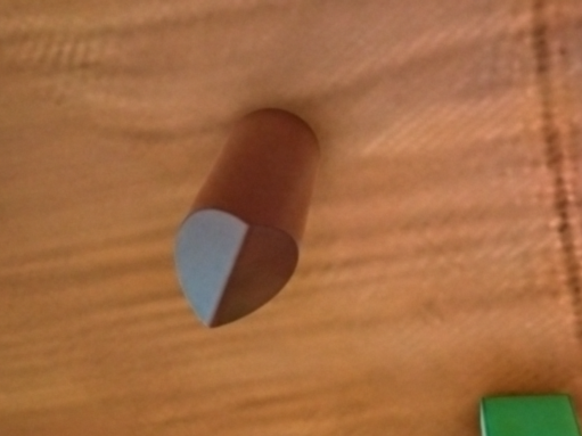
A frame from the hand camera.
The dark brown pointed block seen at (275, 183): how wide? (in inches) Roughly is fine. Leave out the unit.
1
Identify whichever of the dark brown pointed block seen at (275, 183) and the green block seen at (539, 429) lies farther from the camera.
green block
